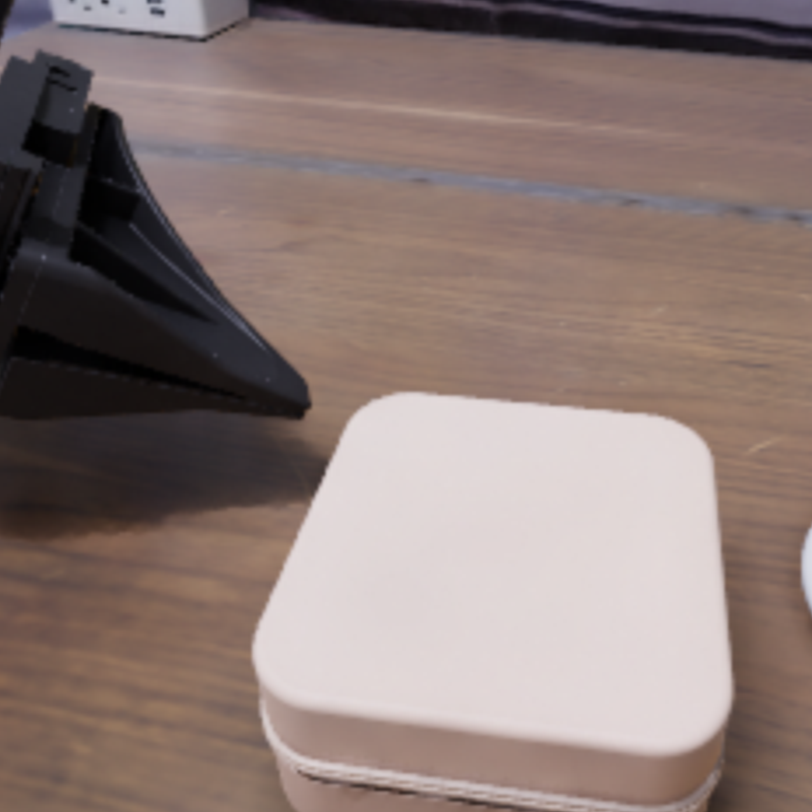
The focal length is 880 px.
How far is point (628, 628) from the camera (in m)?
0.18
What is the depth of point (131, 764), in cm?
20.6
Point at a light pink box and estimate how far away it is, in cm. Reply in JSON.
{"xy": [467, 600], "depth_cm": 18.6}
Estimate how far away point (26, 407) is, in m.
0.23
